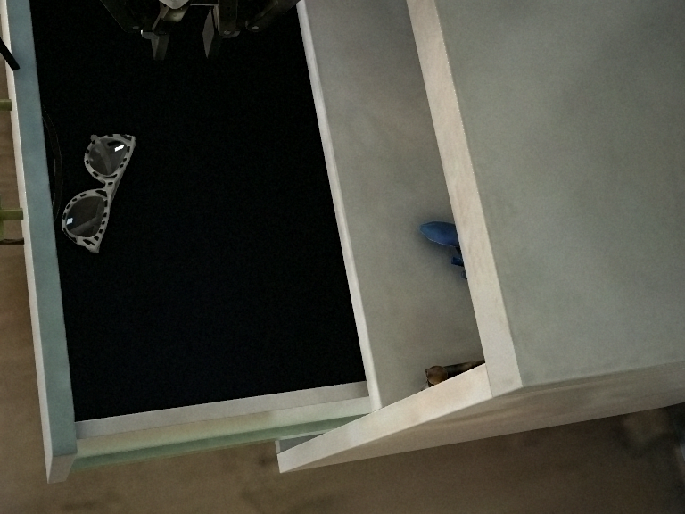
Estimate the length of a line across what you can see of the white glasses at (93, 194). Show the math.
Physical span ≈ 11.6 cm
Edge pixels: (77, 243), (115, 133)
Span in the image = √((115 - 77)² + (243 - 133)²) = 116 px
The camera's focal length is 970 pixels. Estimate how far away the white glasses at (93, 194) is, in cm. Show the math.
Distance from the camera = focal length · physical span / span in the image = 970 · 11.6 / 116 = 97.0 cm
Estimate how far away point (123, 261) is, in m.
0.916
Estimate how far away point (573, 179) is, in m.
0.517
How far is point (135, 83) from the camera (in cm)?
97.1
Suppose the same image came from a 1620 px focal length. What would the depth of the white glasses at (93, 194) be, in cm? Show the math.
Distance from the camera = focal length · physical span / span in the image = 1620 · 11.6 / 116 = 162.0 cm
